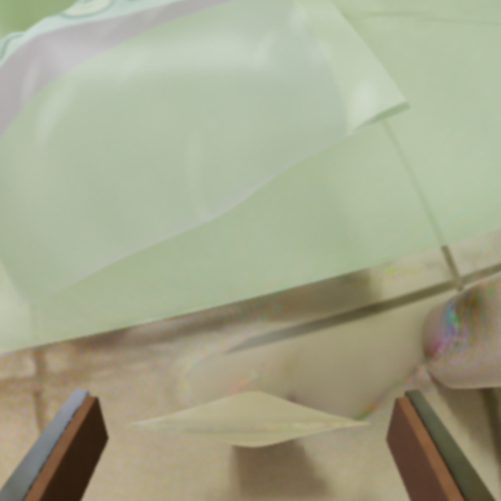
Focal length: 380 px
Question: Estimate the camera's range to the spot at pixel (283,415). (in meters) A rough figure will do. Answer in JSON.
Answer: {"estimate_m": 0.10}

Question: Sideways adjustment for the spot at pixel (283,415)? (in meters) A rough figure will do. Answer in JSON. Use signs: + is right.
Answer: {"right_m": 0.01}

